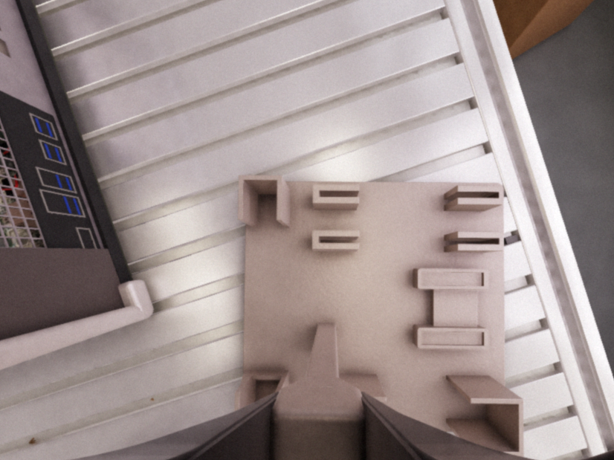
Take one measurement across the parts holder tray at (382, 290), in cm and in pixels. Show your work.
Physical span ≈ 21.7 cm
Edge pixels: (243, 339), (504, 339)
Span in the image = 504 - 243 = 261 px
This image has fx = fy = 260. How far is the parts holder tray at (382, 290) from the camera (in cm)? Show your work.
Distance = focal length × physical span / span in the image = 260 × 21.7 / 261 = 21.6 cm
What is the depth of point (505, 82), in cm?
22.0
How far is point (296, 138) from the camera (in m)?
0.23
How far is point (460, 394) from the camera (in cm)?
21.3
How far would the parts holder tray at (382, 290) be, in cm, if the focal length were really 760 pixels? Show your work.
Distance = focal length × physical span / span in the image = 760 × 21.7 / 261 = 63.2 cm
